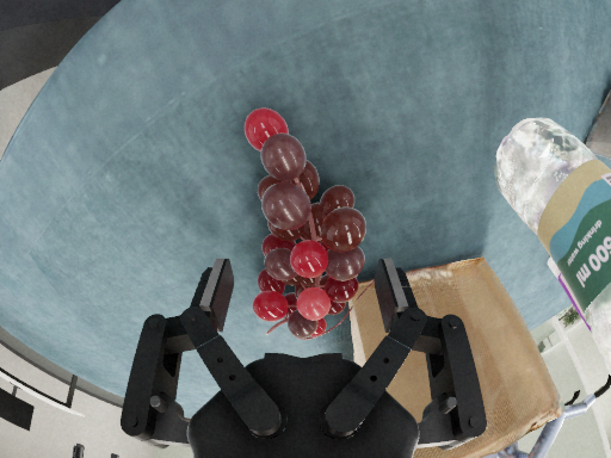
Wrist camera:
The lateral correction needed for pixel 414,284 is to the right.
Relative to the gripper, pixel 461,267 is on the right.
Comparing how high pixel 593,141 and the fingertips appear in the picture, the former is higher.
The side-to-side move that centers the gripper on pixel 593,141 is 23.8cm right.
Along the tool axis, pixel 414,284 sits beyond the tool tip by 1.7cm.
